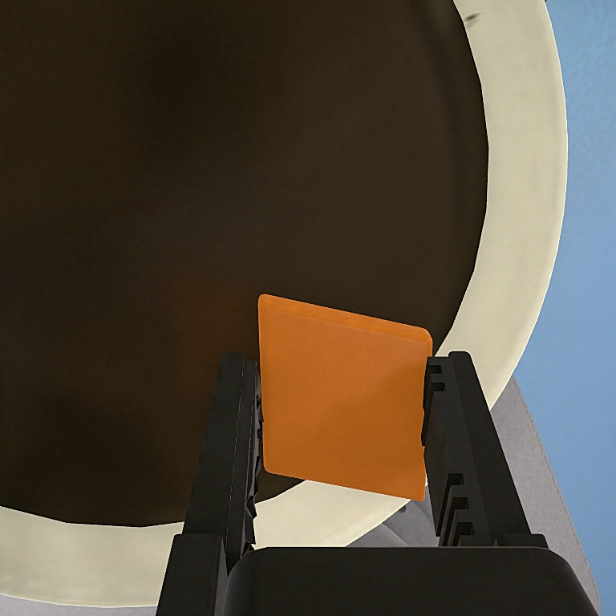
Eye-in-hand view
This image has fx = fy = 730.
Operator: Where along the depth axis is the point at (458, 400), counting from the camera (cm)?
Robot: Maybe 11.4 cm.
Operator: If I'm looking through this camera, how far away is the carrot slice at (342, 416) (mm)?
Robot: The camera is 127 mm from the carrot slice at (342, 416).
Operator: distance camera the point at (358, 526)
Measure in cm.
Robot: 15.7 cm or so.
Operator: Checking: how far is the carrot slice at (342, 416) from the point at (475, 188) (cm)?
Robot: approx 8.2 cm
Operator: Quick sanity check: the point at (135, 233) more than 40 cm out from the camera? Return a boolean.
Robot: False
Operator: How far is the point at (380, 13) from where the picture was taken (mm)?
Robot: 168 mm.
